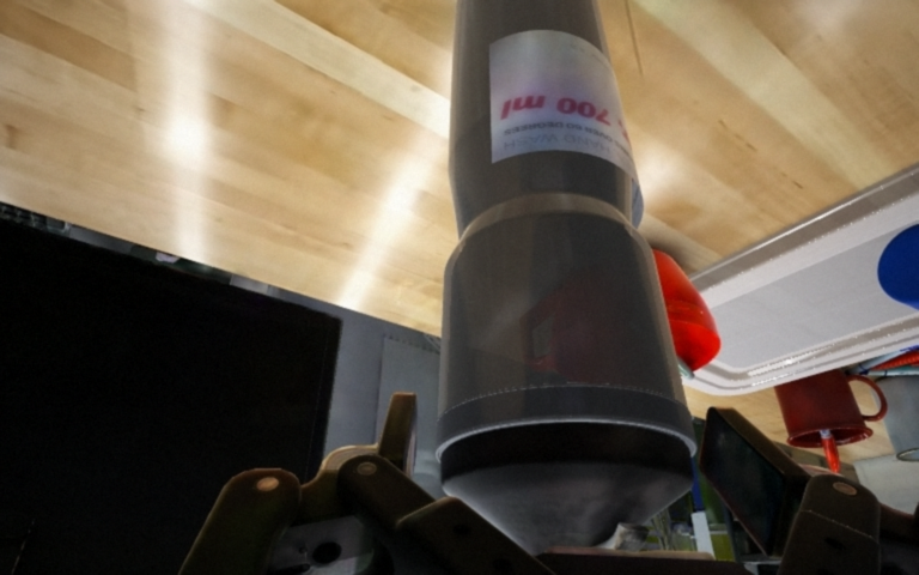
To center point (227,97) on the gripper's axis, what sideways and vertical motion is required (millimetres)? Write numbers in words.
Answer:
left one hundred seventy-one millimetres, then up one hundred sixteen millimetres
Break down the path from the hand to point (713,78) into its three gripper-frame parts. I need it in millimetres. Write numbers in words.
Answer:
right one hundred nineteen millimetres, then up one hundred twenty-five millimetres, then forward one hundred sixty-four millimetres
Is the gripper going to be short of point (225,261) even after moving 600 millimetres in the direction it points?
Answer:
no
